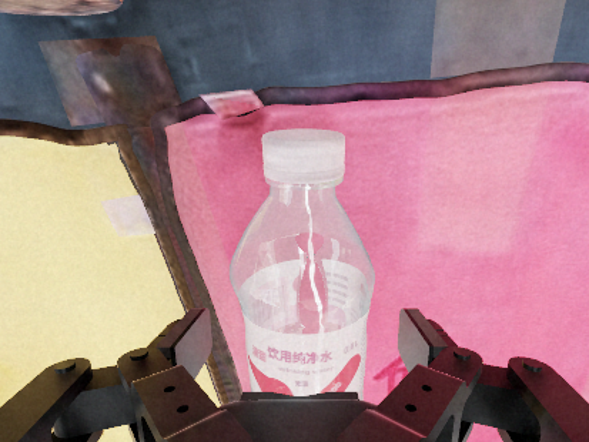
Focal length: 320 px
### In the wrist camera image, does the gripper need to move up or down to point straight at the spot at (275, 91)?
Move up in the image.

### Find the gripper displacement, left-right and up-down in the camera view, that aligns it with the spot at (99, 156).
It needs 4.0 in to the left and 3.0 in up.

### Is the spot at (275, 91) located on the left relative to the gripper in this image? Write 1 for yes and 0 for no.
1

### What's the along-axis gap between the gripper tips and the spot at (275, 91)?
Something like 0.8 in.

### Where do I need to move, side to side and up and down, to be pointing at the spot at (9, 151)?
Roughly 5.7 in to the left and 3.1 in up.

### Report the distance the spot at (9, 151) lies ahead of the fingertips along the gripper's heading.
It's 1.1 in.

